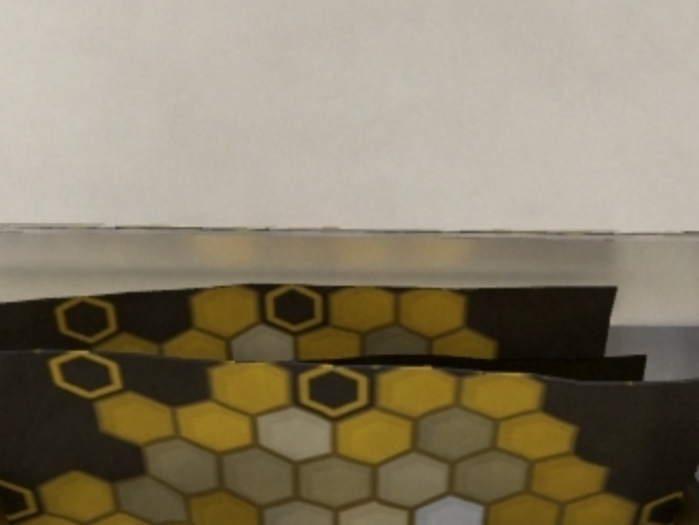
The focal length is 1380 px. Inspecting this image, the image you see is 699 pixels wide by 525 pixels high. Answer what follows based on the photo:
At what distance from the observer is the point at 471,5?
0.436 feet

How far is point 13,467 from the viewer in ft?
0.475

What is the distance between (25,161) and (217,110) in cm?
1.9

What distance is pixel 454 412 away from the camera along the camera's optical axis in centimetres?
13.5

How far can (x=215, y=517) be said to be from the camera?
0.484 ft

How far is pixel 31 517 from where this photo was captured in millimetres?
151

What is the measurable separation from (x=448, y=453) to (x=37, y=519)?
0.155 ft

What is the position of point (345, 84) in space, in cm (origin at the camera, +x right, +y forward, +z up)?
(0.0, 13.1, 1.7)

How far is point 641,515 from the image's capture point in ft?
0.482

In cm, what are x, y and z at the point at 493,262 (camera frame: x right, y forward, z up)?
(1.6, 15.0, 0.0)

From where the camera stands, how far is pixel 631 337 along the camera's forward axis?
9.47 inches

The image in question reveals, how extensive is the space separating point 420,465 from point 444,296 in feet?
0.086

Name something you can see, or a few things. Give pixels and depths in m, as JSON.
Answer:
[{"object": "packet", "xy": [215, 505], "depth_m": 0.146}]

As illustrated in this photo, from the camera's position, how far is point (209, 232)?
0.131 m
